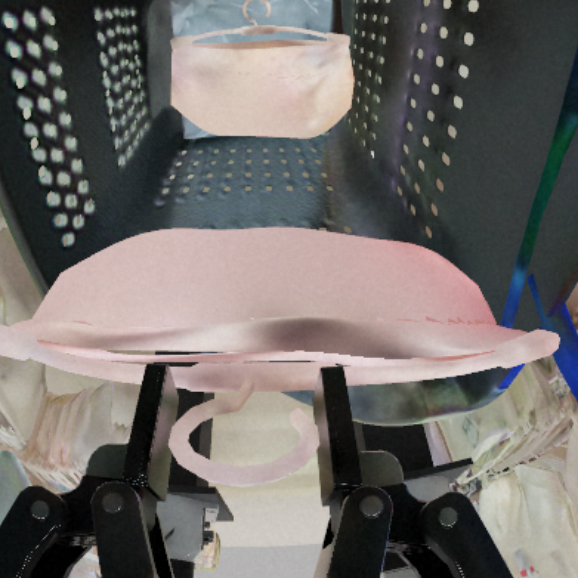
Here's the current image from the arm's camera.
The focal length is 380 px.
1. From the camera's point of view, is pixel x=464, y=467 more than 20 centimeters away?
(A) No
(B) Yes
B
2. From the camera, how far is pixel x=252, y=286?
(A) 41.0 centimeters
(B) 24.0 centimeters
B
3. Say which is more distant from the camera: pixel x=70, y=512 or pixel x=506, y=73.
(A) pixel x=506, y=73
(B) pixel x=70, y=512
A
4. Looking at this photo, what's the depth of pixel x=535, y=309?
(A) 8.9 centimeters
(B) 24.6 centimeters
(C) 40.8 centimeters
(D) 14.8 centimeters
B
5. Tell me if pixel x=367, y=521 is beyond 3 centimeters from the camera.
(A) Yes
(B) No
A
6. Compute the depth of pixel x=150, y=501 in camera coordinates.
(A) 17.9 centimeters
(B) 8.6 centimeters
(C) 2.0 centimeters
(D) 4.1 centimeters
B
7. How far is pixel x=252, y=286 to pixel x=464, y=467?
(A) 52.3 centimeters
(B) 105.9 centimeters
A
